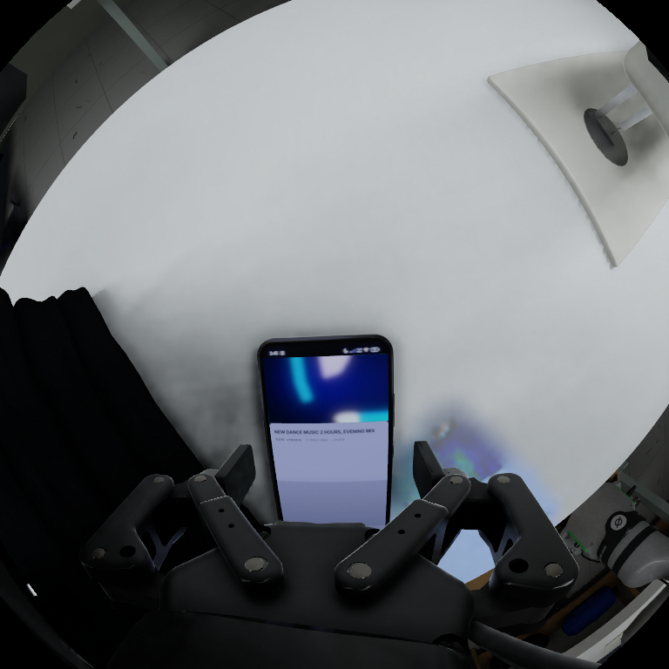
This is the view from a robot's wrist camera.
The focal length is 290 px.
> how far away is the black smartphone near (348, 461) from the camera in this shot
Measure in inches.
Roughly 6.5 in.
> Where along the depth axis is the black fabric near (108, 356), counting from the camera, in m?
Around 0.151 m.
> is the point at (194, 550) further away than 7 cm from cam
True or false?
true
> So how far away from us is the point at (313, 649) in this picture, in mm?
The point at (313, 649) sits about 22 mm away.
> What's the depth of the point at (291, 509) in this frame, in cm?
Close to 17.0 cm.
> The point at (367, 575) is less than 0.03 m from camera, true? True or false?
false
